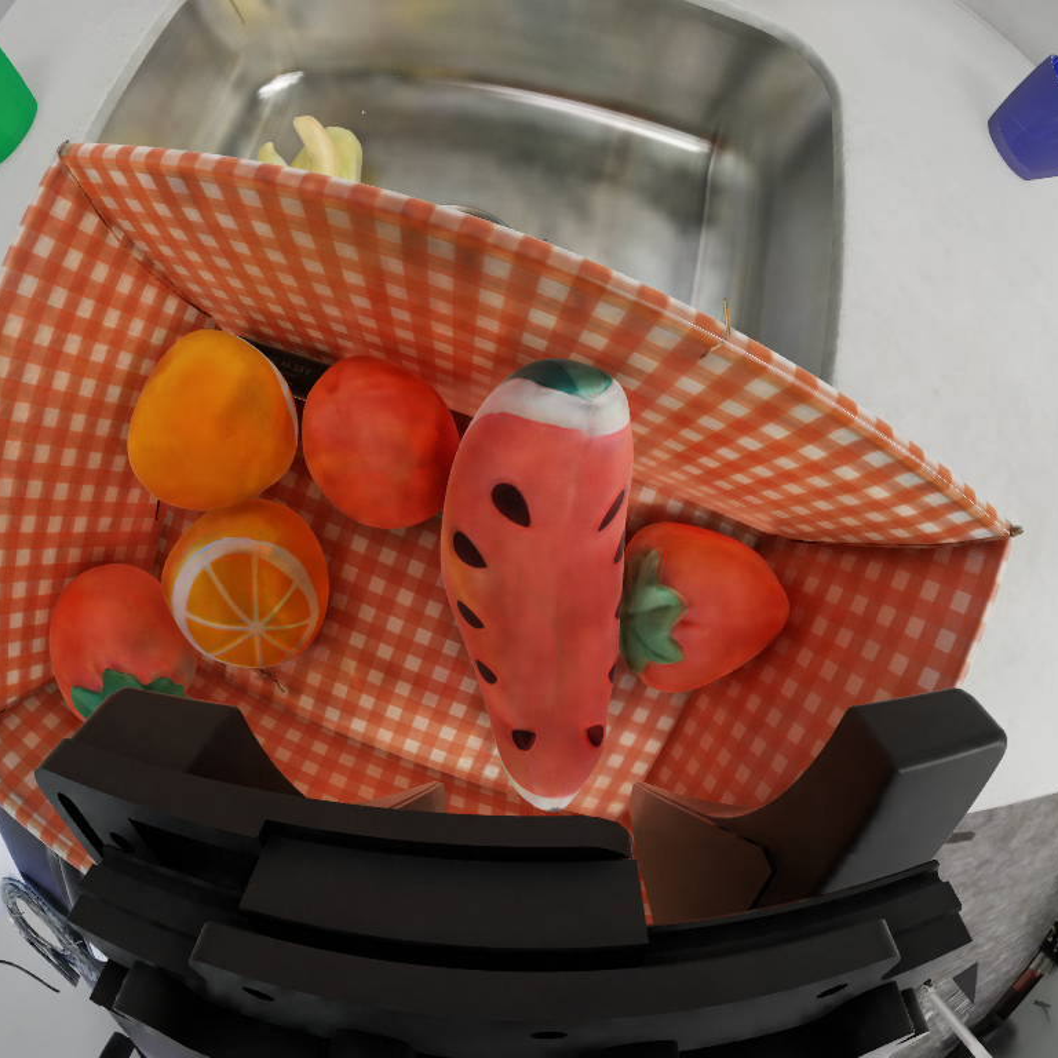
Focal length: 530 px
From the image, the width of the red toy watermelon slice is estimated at 49 mm.
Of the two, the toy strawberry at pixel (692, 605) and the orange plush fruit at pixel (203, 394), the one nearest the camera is the orange plush fruit.
